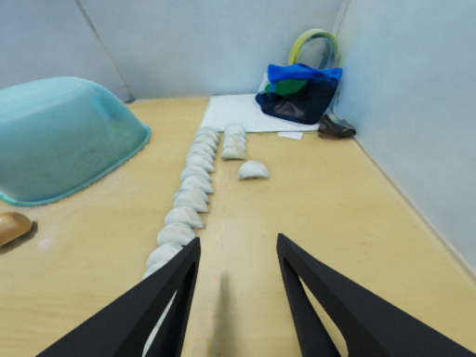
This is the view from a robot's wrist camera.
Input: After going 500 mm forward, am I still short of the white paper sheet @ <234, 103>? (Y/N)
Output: N
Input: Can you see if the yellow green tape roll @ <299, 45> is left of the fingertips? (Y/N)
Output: N
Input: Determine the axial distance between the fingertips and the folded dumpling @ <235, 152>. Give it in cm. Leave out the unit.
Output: 15.5
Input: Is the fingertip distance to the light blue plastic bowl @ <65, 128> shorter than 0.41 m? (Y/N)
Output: Y
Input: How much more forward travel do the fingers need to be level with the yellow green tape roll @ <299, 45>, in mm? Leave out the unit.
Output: 272
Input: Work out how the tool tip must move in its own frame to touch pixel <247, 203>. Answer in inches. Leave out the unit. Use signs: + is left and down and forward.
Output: (-0.6, 0.8, 3.4)
